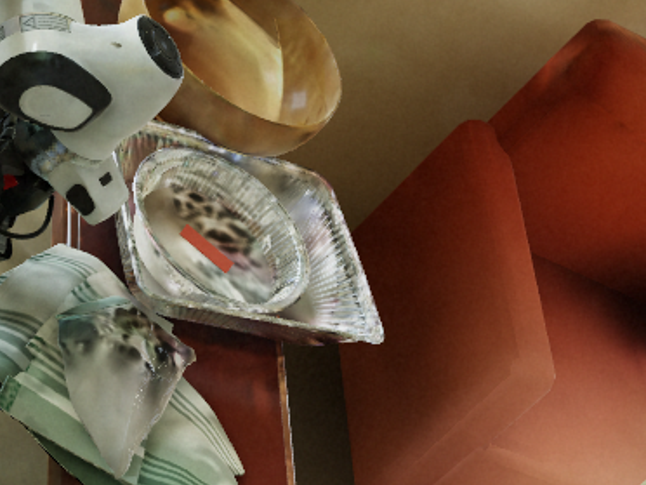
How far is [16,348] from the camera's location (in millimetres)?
1996

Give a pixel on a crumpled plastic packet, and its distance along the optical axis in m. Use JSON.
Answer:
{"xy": [112, 369], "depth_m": 2.010}

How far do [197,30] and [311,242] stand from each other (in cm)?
31.2

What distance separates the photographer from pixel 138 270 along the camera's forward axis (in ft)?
6.966

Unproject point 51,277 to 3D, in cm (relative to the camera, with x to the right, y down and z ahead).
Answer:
(-27.3, 3.5, 210.0)

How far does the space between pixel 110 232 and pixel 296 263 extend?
0.213 m

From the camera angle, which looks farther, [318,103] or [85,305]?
[318,103]

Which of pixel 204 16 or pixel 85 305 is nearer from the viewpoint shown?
pixel 85 305

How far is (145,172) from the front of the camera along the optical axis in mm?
2234

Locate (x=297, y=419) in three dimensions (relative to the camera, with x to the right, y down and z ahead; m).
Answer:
(-0.048, 0.337, 3.964)

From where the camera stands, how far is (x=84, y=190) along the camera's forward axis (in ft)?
6.509

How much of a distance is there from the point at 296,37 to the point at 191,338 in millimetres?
480

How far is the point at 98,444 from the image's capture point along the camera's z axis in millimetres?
1995

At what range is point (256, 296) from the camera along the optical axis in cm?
227.6

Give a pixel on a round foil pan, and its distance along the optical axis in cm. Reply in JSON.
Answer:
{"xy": [237, 218], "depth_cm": 234.6}

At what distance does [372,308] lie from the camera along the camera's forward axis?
230.6 cm

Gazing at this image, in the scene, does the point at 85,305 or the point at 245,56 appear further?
the point at 245,56

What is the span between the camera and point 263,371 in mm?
2231

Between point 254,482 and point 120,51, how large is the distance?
0.481 metres
